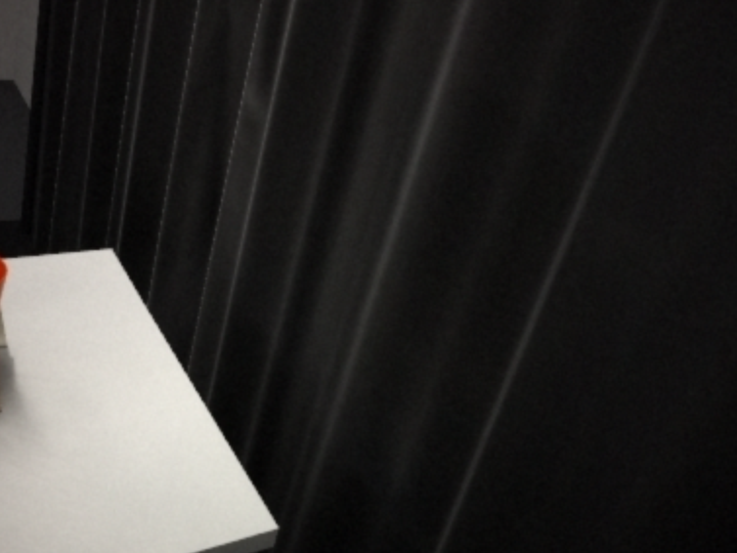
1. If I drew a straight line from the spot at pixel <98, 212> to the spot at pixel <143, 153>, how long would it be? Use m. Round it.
Close to 0.4 meters.
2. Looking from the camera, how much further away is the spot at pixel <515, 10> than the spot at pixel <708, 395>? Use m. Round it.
0.2 meters.
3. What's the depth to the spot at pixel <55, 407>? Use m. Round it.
Around 1.3 meters.
